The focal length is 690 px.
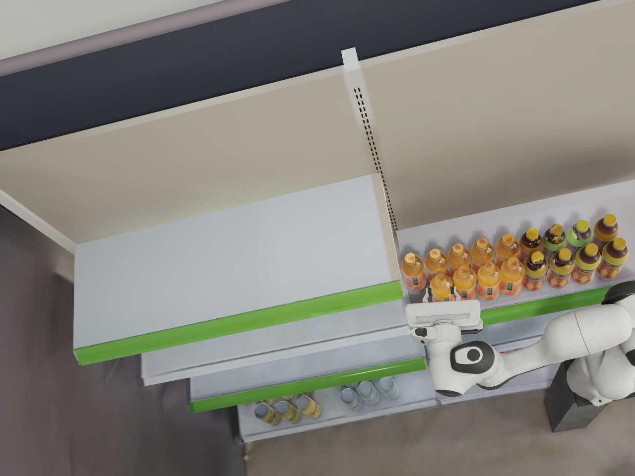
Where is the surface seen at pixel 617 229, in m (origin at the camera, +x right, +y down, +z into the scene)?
(0.821, -0.024, 1.877)

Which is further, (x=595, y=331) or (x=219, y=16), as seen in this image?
(x=595, y=331)

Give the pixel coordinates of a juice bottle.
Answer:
(491, 274)

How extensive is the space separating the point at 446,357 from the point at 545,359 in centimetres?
24.4

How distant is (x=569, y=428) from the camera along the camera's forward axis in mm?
2861

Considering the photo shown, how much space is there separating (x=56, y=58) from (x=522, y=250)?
1298 mm

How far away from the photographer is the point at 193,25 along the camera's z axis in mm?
1361

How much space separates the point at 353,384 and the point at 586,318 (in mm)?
1552

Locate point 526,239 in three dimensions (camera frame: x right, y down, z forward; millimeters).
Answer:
(579, 3, 1901)

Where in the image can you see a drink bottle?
[583,258]

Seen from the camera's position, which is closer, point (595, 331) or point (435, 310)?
point (595, 331)

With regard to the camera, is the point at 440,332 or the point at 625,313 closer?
the point at 625,313

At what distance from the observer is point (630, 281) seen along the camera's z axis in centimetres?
169.4

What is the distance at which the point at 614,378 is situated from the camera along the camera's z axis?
1.90 metres

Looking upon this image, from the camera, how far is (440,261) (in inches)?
76.12

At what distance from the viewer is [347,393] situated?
2854 millimetres

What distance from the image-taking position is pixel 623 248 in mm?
1809

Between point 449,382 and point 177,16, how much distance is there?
3.527ft

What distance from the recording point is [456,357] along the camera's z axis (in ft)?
5.69
